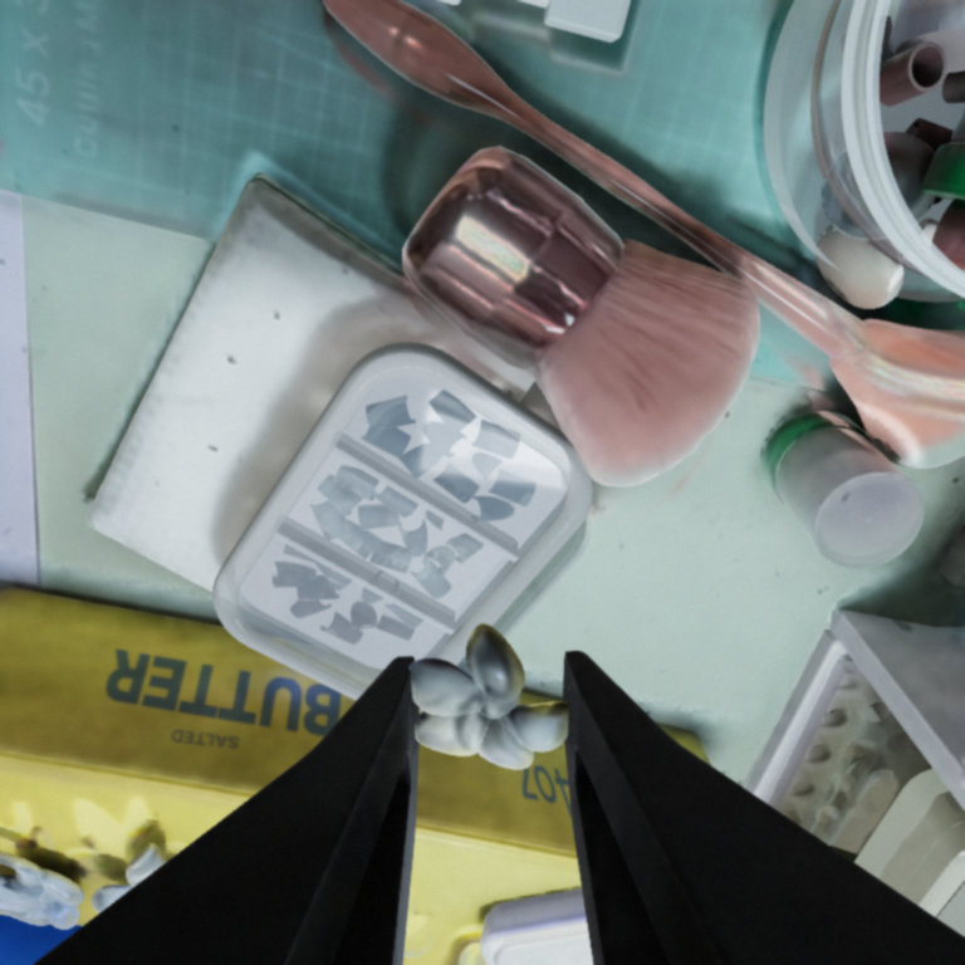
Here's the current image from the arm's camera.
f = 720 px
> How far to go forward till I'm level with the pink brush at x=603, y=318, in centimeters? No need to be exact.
6
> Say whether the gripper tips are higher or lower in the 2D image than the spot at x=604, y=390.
Lower.
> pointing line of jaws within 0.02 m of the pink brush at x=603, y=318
No.
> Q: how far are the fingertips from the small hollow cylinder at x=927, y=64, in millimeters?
138
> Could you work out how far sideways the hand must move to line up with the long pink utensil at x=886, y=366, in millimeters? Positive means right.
98
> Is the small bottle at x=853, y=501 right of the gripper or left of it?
right
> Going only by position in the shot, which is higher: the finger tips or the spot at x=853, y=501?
The spot at x=853, y=501.
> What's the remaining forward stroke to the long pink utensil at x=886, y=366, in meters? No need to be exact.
0.08
